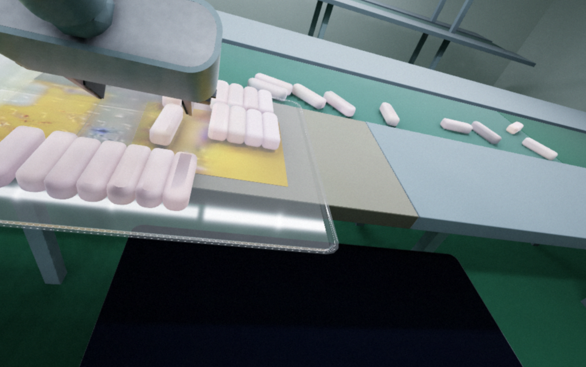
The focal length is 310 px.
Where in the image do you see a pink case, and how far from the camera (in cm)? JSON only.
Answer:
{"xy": [179, 182], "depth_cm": 37.8}

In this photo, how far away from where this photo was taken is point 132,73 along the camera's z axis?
20.9 centimetres

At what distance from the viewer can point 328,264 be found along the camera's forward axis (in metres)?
0.767

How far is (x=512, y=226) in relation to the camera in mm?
566

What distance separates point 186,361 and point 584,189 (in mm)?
1031

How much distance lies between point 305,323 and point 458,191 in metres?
0.410

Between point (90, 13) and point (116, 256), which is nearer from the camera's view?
point (90, 13)

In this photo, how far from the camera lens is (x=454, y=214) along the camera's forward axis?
545 mm

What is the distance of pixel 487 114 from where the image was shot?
44.68 inches

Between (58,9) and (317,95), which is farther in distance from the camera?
(317,95)

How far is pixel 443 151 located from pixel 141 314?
0.738 metres

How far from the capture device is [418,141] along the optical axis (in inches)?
29.22

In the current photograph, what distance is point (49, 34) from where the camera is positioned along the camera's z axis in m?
0.172

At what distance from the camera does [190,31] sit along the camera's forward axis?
191 millimetres

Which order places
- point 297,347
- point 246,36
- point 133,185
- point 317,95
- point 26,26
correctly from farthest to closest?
1. point 246,36
2. point 317,95
3. point 297,347
4. point 133,185
5. point 26,26

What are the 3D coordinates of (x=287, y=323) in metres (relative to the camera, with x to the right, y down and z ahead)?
(-0.012, 0.285, 0.622)

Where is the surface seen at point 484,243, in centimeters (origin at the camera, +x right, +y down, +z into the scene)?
(110.4, 34.6, 176.5)

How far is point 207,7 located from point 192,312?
0.551m
